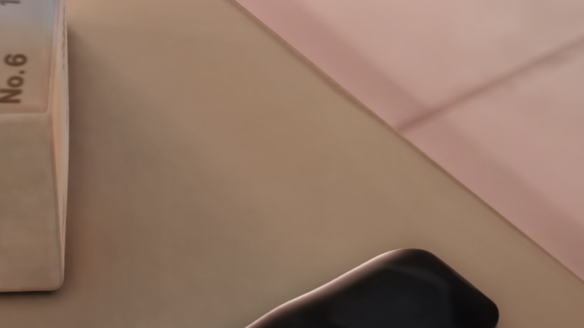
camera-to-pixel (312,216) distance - 1039 millimeters.
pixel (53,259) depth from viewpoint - 997 millimeters.
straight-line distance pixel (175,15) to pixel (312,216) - 116 millimeters.
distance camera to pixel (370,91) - 1817 millimeters.
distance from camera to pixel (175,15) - 1120 millimeters.
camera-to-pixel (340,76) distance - 1826 millimeters.
